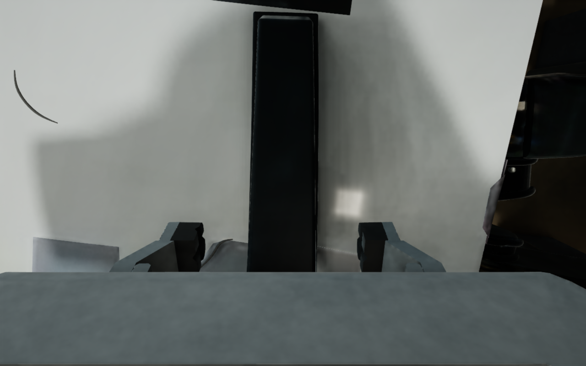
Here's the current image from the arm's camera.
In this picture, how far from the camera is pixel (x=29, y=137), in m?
Approx. 0.217 metres.
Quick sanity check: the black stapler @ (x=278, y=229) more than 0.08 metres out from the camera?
Yep.
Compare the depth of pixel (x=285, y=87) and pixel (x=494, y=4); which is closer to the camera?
Pixel (x=285, y=87).
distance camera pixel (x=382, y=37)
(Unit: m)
Approx. 0.212 metres.
